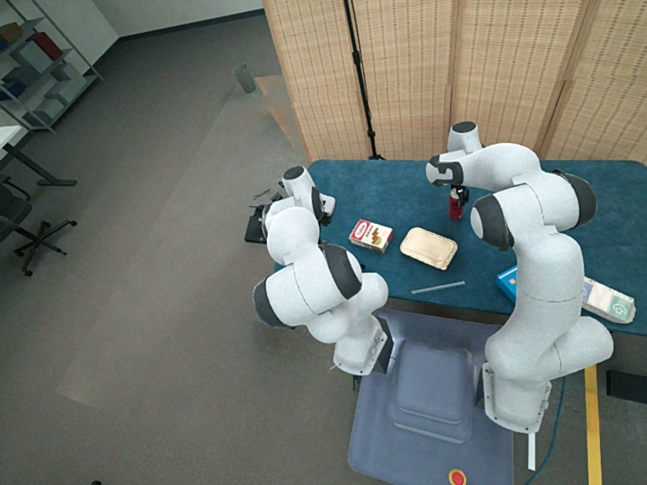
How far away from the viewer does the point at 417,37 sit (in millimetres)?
1663

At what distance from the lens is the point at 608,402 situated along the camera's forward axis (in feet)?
4.929

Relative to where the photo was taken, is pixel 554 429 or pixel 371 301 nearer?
pixel 371 301

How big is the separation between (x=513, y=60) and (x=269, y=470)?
2374 millimetres

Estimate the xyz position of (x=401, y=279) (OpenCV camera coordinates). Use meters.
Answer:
(0.305, 0.143, 1.290)

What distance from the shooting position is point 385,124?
217.0 cm

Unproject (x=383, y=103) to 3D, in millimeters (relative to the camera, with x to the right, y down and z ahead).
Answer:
(372, -861, 2036)

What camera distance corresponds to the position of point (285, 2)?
1.648 m

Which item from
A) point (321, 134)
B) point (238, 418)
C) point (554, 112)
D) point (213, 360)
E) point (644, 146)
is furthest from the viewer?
point (321, 134)

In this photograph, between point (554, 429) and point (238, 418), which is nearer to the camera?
point (554, 429)

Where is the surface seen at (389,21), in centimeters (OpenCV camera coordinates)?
(32.7, -109.4, 163.0)

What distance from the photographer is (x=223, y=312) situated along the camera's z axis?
2310 mm

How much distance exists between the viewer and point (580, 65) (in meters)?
1.419

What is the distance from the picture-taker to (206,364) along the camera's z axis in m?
2.137

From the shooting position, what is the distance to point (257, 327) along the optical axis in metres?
2.178

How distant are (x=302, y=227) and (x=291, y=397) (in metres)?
1.545

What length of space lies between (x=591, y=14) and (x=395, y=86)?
896 millimetres

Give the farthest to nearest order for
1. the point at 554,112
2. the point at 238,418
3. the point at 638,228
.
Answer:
the point at 238,418
the point at 554,112
the point at 638,228

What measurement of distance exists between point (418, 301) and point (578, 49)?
1256 millimetres

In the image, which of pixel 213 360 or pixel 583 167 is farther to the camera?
pixel 213 360

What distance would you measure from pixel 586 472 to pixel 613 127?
4.988ft

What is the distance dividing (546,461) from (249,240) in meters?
2.139

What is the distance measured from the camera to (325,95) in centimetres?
208.2
